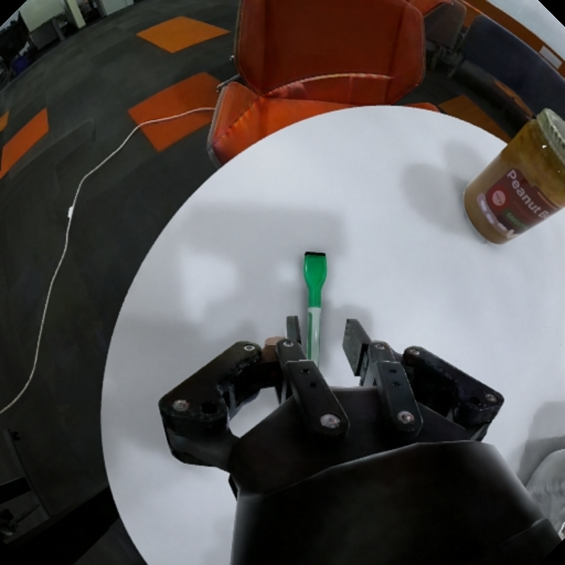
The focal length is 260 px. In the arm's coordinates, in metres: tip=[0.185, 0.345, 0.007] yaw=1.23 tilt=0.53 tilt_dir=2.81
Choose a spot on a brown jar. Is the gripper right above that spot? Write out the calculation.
Brown jar: pixel (505, 191)
Spot straight below the gripper: (313, 333)
Offset right in the picture: about 0.187 m
Offset up in the picture: about 0.130 m
Picture right, in the arm's axes = (cos(yaw), sin(yaw)) = (cos(1.23), sin(1.23)) = (0.334, 0.942)
Picture up, in the arm's axes = (-sin(yaw), cos(yaw)) = (-0.942, 0.334)
Move = offset right * picture right + offset up * picture up = 0.187 * (0.334, 0.942) + 0.130 * (-0.942, 0.334) = (-0.060, 0.220) m
Target = tip + move = (0.185, 0.345) + (-0.060, 0.220) = (0.125, 0.565) m
Length of the move = sqrt((-0.060)^2 + 0.220^2) = 0.228 m
Lined up (within 0.02 m)? 0.228 >= 0.02, so no
